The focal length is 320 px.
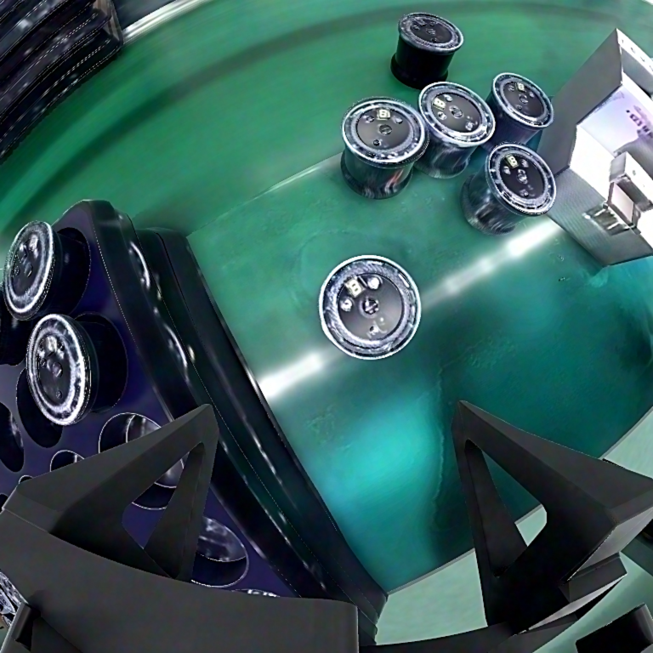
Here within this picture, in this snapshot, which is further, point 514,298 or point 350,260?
point 514,298

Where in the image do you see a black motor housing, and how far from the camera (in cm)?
(428, 45), 22.7 cm

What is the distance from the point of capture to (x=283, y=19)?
30.3 cm

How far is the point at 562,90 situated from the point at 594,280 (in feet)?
0.818

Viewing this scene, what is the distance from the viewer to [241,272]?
0.960ft

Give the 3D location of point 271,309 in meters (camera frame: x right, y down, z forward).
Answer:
(-0.050, -0.016, 0.292)

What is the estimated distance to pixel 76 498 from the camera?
1.66 inches

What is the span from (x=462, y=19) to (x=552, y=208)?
1.116ft

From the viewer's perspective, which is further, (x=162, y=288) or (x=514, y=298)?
(x=514, y=298)

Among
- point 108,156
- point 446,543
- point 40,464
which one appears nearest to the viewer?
point 40,464

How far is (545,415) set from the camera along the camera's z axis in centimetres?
28.3

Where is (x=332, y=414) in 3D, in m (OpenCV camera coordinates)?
(0.006, 0.081, 0.289)

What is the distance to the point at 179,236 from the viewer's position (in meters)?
0.287

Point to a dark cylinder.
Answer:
[388, 318]

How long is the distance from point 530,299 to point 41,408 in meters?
0.431

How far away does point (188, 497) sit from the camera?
0.290 ft

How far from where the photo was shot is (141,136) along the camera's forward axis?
303mm

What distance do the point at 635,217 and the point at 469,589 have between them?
156.0cm

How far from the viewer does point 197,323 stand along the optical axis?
263mm
